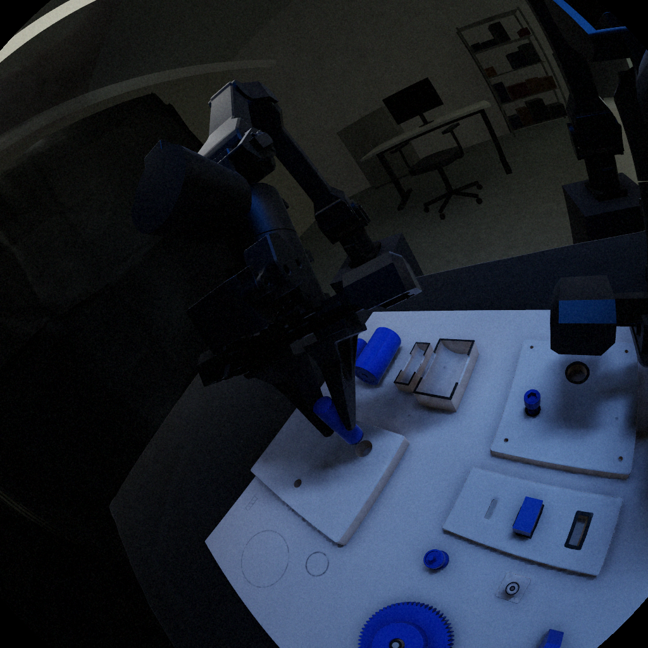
Can you tell if the large blue cylinder at pixel (370, 368) is closer to the camera than the blue upright cylinder at pixel (323, 410)? True or false? Answer: false
Given pixel (522, 485) and the blue block at pixel (531, 504), return the one closer to the camera. Answer: the blue block at pixel (531, 504)
What's the depth of pixel (536, 438) in this frame? Round it. Answer: 16 centimetres
How far is pixel (311, 274) from me, looking through this camera? Round it. Answer: 21 centimetres
Distance of pixel (439, 347) from camera < 10 centimetres? True or false? Answer: false
Tell me the distance from the viewpoint to pixel (360, 252). Round it. Answer: 57 centimetres
